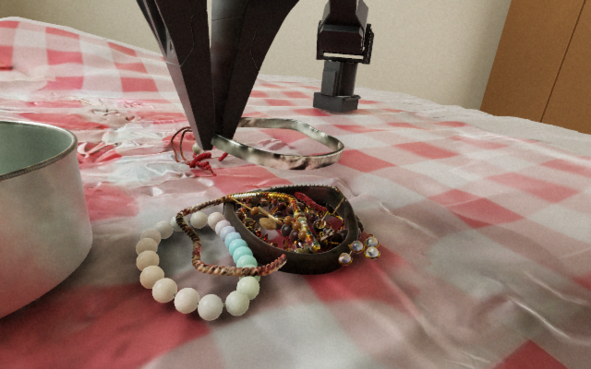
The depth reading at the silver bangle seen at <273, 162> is 0.119 metres.
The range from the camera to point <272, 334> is 0.118 metres.
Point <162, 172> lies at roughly 0.258 metres from the camera.
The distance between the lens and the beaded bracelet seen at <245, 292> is 0.127 metres.
